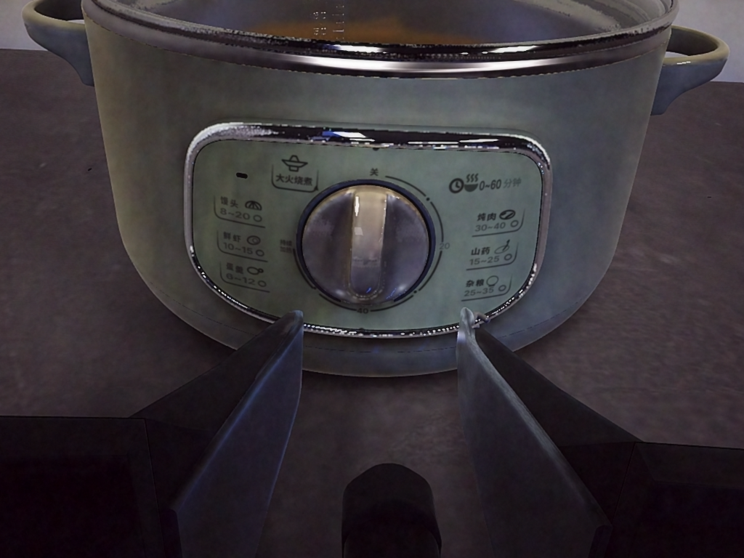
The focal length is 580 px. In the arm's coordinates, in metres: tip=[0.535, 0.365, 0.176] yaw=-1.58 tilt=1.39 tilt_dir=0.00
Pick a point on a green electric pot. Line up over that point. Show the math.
Green electric pot: pixel (430, 215)
Going straight down, the gripper lands at: (366, 537)
Gap right in the image ≈ 0.015 m
Gap up in the image ≈ 0.047 m
Image right, in the arm's axes = (cos(yaw), sin(yaw)) = (cos(-1.58), sin(-1.58)) = (-0.009, -1.000)
Image up, in the arm's axes = (-sin(yaw), cos(yaw)) = (1.000, -0.009)
Move = gap right × image right + gap up × image up = 0.015 × (-0.009, -1.000) + 0.047 × (1.000, -0.009) = (0.047, -0.015) m
Goal = tip + move = (0.535, 0.365) + (0.047, -0.015) = (0.582, 0.350) m
Distance to move = √(0.047² + (-0.015)²) = 0.049 m
Lined up already (within 0.02 m)? 0.049 ≥ 0.02, so no
